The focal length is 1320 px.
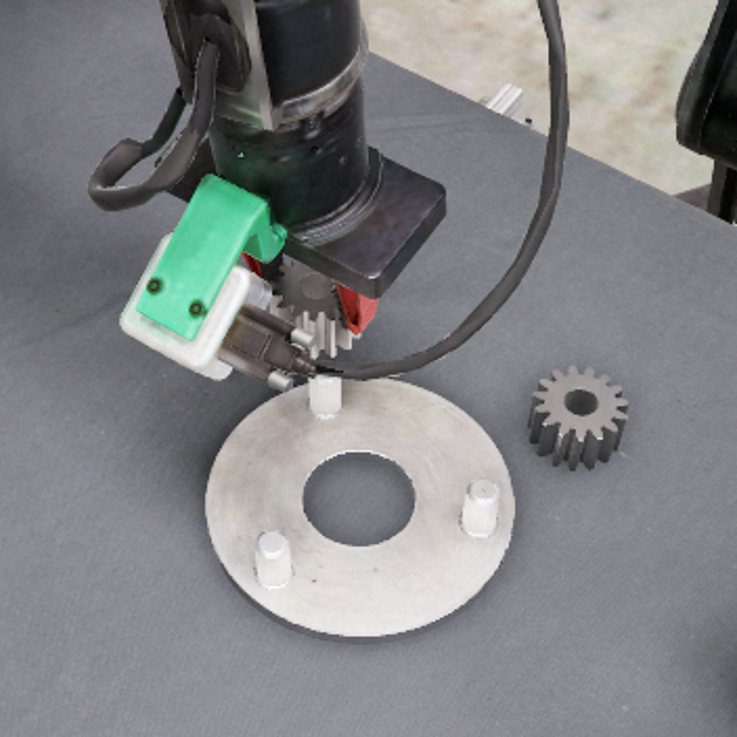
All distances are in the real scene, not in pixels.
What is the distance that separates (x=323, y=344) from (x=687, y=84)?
21.04 inches

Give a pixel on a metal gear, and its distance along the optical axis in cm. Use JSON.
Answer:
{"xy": [560, 409], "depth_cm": 60.2}

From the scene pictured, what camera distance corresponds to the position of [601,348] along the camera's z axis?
657mm

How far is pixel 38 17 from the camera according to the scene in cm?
81.4

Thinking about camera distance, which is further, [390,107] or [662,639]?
[390,107]

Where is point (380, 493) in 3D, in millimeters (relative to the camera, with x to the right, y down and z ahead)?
(5, 57, 602)

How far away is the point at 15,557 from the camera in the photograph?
1.892ft

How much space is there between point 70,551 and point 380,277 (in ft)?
0.655

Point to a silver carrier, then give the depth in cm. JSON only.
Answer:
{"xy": [438, 551], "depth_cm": 57.5}

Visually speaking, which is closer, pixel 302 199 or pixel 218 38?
pixel 218 38

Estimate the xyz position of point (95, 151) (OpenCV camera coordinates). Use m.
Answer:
(-0.153, -0.122, 0.740)

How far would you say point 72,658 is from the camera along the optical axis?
547 mm

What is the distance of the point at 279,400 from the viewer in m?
0.624

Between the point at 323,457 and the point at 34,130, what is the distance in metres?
0.285

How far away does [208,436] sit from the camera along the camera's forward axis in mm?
620

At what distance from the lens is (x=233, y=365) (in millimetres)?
478

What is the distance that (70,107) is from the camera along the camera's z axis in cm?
76.3

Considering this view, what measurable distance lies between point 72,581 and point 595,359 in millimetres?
271

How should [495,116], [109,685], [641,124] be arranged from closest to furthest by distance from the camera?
[109,685], [495,116], [641,124]
